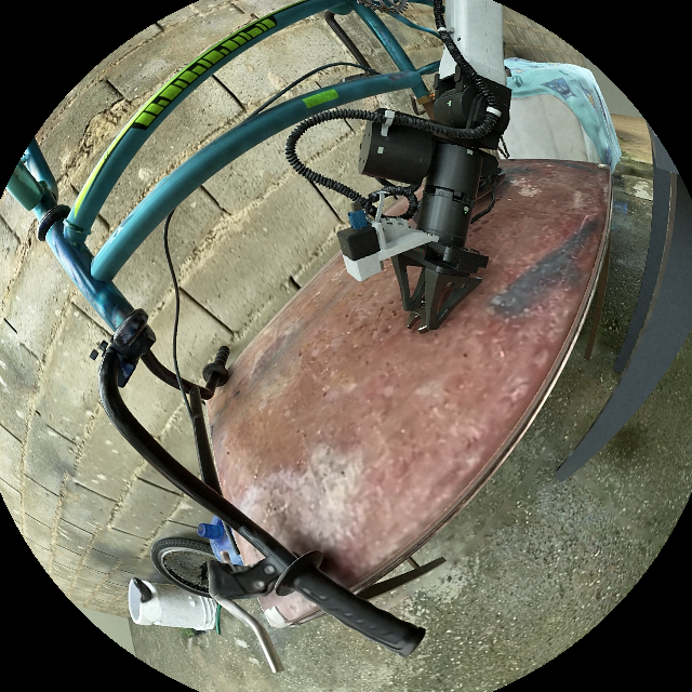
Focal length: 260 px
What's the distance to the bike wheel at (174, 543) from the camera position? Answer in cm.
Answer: 68.7 centimetres.
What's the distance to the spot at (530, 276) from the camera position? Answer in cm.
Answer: 25.0 centimetres.
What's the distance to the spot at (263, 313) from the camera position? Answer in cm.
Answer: 65.1 centimetres.
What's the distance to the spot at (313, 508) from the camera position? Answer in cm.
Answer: 23.6 centimetres.
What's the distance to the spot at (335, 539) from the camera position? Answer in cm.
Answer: 20.1 centimetres.
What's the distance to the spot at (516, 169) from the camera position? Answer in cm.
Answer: 40.3 centimetres.
